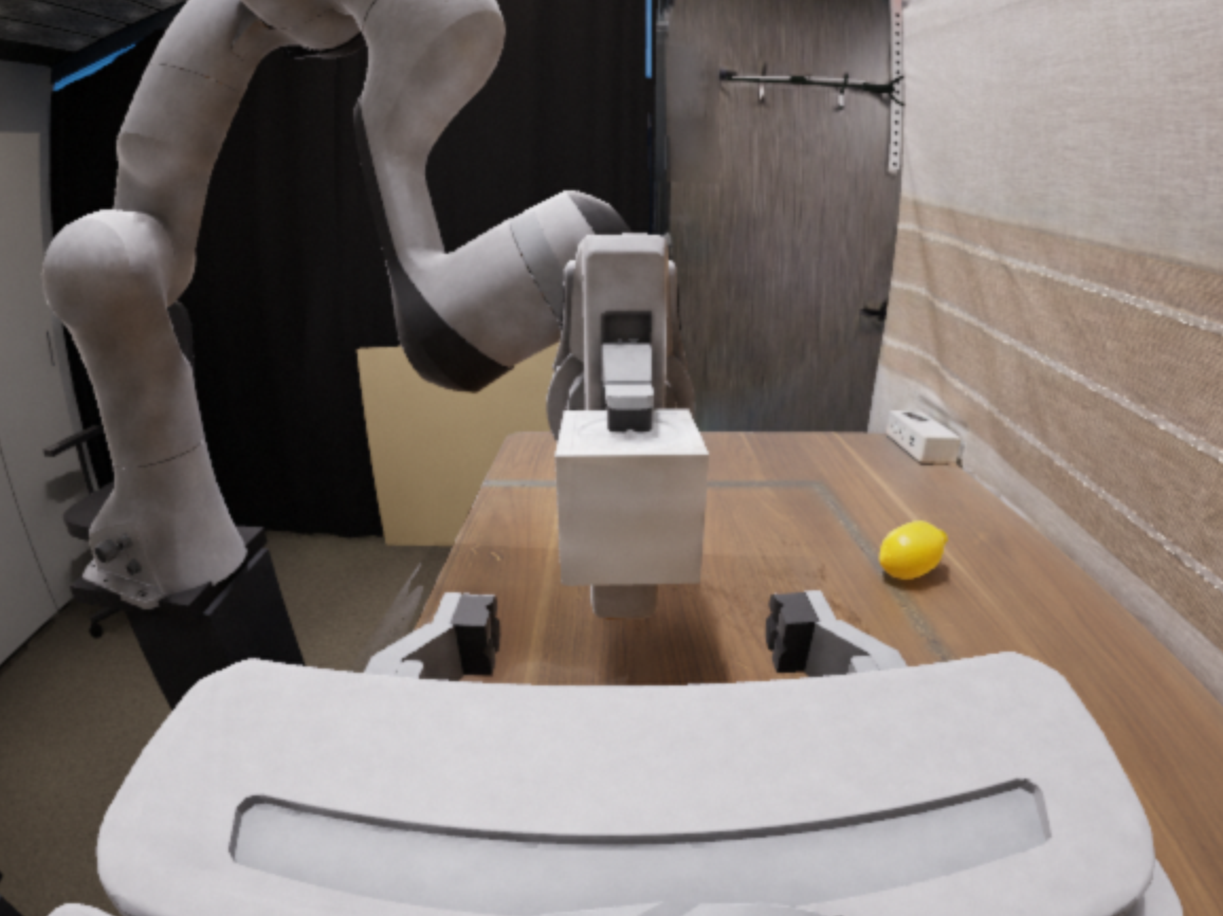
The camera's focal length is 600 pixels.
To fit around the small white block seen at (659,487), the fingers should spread 5 centimetres.
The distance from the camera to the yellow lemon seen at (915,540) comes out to 54 centimetres.
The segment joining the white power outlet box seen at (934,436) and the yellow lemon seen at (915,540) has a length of 38 centimetres.
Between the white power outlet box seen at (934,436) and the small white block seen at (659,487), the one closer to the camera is the small white block.
